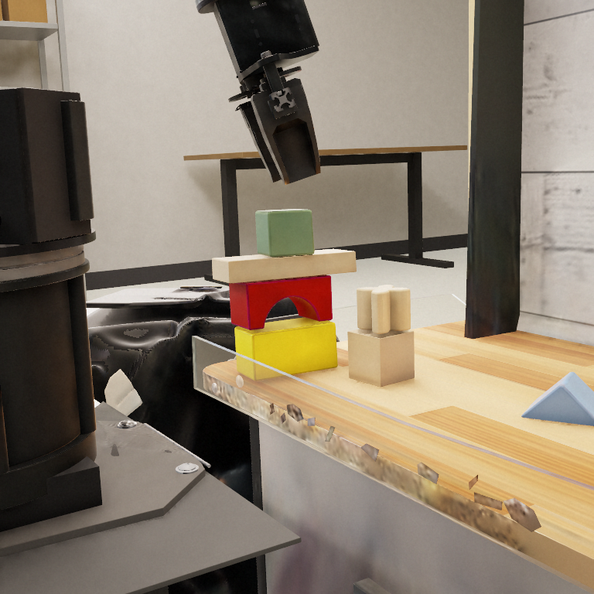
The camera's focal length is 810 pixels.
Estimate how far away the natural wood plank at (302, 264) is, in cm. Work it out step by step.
True span ≈ 9.3 cm
Edges: (212, 271), (355, 260)
Apparent span = √((355 - 212)² + (271 - 260)²) = 143 px
Distance = focal length × true span / apparent span = 810 × 9.3 / 143 = 52.7 cm
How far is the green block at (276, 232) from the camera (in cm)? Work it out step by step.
True span ≈ 3.8 cm
Edges: (256, 234), (313, 231)
Apparent span = √((313 - 256)² + (234 - 231)²) = 57 px
Distance = focal length × true span / apparent span = 810 × 3.8 / 57 = 54.0 cm
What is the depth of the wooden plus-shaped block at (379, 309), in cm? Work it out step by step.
True span ≈ 3.2 cm
Edges: (357, 309), (410, 309)
Apparent span = 410 - 357 = 53 px
Distance = focal length × true span / apparent span = 810 × 3.2 / 53 = 48.9 cm
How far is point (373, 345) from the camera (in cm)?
48.4
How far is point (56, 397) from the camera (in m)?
0.275
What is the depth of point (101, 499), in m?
0.280
